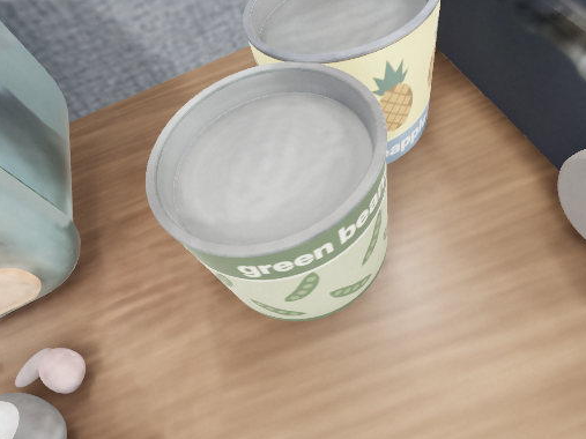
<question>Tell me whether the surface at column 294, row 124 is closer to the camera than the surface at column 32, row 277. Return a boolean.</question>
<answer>true</answer>
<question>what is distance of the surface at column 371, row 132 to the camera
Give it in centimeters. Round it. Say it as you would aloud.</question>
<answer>nine centimetres</answer>
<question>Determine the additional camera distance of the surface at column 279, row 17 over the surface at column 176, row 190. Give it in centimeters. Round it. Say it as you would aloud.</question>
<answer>three centimetres</answer>
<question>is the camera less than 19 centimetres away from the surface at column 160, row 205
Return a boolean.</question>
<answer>true</answer>
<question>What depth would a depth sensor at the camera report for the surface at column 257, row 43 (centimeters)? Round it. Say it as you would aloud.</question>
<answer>eleven centimetres</answer>
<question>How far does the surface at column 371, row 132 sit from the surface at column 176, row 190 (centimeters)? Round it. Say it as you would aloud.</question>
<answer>six centimetres</answer>
